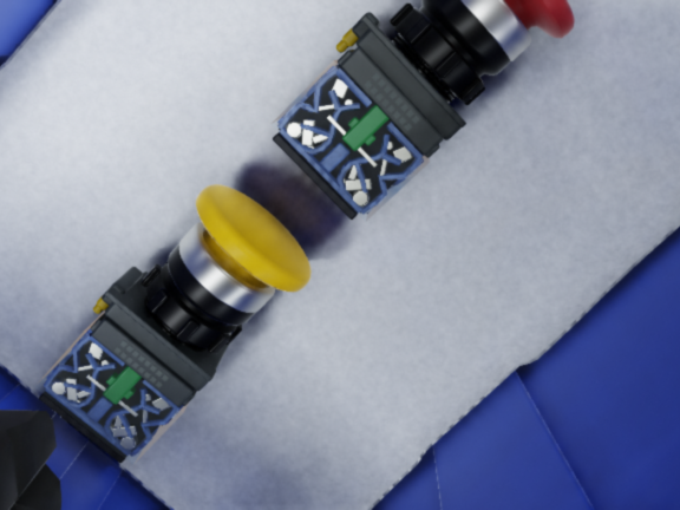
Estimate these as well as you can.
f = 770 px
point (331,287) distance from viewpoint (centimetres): 24.1
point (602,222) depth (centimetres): 23.3
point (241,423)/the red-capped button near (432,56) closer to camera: red-capped button near (432,56)
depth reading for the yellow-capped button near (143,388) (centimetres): 21.8
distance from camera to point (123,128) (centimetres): 23.2
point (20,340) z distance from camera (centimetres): 24.8
